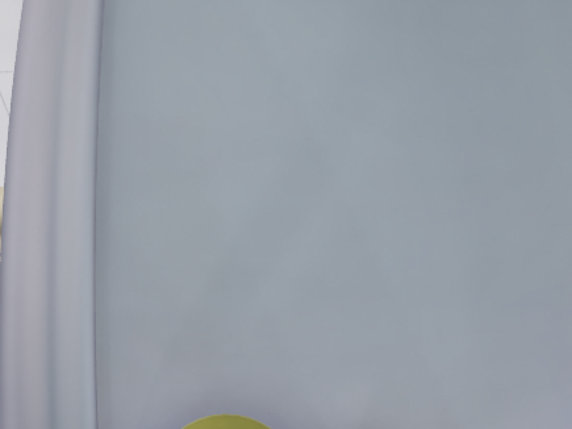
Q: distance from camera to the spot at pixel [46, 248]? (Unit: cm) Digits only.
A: 12
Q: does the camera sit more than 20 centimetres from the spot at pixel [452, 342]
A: Nope.
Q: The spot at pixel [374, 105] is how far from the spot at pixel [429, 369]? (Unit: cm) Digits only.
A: 6
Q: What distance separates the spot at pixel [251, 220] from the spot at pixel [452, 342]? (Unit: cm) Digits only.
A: 5
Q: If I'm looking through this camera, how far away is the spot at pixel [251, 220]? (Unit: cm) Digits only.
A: 12
